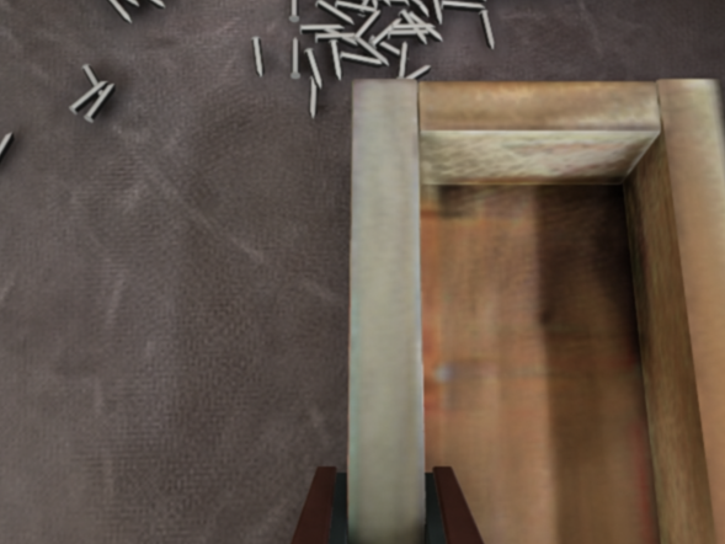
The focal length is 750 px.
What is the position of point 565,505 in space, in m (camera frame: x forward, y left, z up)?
(0.167, -0.045, -0.052)

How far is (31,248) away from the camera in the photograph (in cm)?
22.0

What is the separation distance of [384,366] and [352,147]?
48mm

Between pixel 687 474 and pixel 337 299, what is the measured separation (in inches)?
4.02

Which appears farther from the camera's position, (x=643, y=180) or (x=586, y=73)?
(x=586, y=73)

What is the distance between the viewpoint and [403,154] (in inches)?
6.39

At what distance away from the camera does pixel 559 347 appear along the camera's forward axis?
0.585ft

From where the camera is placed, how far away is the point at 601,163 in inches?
7.02

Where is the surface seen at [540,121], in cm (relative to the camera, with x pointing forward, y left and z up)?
(16.5, -3.9, 3.3)

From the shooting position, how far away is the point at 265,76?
0.237m

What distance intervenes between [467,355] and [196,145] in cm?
10.8

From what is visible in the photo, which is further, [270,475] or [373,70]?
[373,70]

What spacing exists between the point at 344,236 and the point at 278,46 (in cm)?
6.8

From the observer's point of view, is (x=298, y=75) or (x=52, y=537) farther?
(x=298, y=75)

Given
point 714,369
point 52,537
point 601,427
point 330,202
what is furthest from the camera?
point 330,202

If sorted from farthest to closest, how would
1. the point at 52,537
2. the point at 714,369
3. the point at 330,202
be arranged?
the point at 330,202 → the point at 52,537 → the point at 714,369

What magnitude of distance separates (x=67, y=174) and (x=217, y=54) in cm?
5.9

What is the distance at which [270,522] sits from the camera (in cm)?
19.6

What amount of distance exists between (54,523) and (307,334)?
0.082 meters

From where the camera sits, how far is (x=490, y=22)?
0.243 meters

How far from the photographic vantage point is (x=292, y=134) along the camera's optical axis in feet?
0.758

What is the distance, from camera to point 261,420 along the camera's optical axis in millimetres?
204

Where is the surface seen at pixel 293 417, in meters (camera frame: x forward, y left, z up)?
(0.204, 0.019, -0.040)
